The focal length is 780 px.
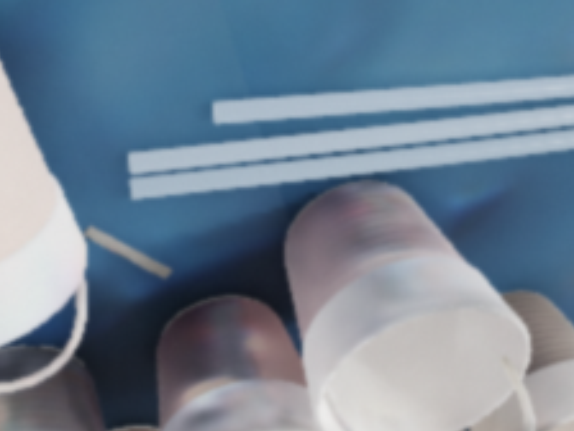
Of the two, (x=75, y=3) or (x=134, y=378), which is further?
(x=134, y=378)

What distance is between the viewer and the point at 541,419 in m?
0.30

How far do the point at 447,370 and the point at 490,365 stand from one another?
0.02 m

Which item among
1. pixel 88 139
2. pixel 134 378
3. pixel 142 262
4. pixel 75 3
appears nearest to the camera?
pixel 75 3

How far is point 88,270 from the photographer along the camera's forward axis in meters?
0.29

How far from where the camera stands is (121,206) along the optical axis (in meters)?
0.28

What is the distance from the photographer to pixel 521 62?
286 millimetres

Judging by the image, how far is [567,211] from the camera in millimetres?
341

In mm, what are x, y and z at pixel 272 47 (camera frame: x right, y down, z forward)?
(-5, -52, 257)

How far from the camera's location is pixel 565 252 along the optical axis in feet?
1.17

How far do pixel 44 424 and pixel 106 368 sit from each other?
57mm

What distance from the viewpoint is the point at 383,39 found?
0.872ft

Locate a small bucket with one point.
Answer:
[434, 365]

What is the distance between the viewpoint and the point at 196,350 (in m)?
0.29

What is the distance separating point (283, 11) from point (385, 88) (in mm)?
49

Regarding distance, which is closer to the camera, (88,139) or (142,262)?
(88,139)

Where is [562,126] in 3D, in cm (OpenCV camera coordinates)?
(10.3, -3.2, 31.0)

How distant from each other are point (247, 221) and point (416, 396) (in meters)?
0.09

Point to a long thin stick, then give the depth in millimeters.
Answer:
(349, 103), 269 millimeters
